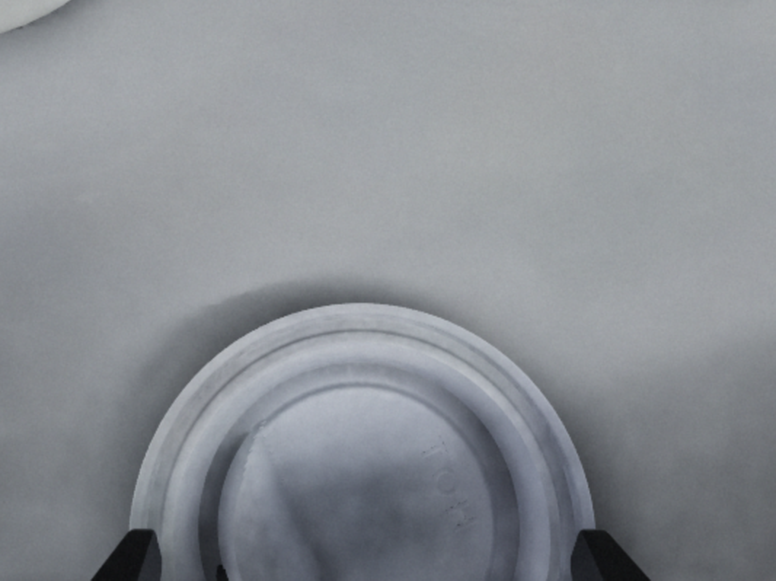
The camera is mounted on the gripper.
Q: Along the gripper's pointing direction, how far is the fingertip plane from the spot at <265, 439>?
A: 3.7 cm
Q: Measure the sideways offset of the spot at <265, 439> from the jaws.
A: 2.1 cm to the left
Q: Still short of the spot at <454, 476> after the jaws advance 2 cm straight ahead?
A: Yes
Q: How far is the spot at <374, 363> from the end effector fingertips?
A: 5.1 cm
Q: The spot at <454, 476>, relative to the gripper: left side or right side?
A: Right
